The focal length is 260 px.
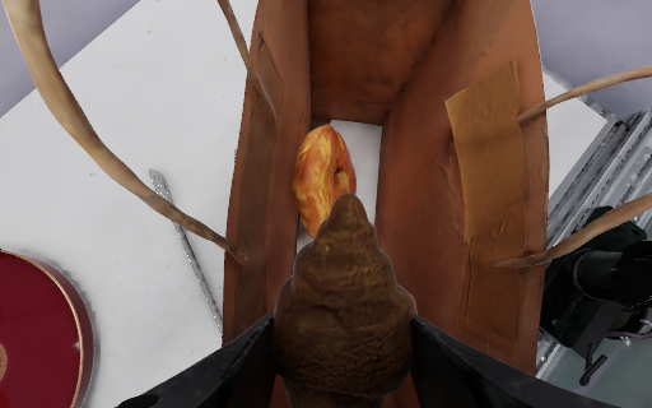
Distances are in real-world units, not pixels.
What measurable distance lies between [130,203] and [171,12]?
0.321m

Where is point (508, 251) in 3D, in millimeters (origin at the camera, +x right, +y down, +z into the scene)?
(96, 25, 137)

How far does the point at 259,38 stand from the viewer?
0.457 ft

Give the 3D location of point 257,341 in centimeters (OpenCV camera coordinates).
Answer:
(-2.2, 4.4, 8.4)

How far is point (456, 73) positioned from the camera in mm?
201

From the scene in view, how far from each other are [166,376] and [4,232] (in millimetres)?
310

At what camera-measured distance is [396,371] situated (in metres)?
0.101

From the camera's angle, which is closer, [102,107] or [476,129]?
[476,129]

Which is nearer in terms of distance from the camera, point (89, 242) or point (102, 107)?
point (89, 242)

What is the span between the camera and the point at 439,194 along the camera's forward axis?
0.215 meters

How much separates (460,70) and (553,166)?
326 mm

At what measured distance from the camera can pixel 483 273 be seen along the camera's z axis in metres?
0.153

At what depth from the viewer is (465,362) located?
0.229ft

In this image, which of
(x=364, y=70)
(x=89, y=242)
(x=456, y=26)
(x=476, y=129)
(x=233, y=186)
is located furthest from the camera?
(x=89, y=242)

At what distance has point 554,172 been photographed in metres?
0.401

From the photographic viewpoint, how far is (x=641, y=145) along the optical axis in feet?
1.350

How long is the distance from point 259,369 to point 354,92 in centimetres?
31.5
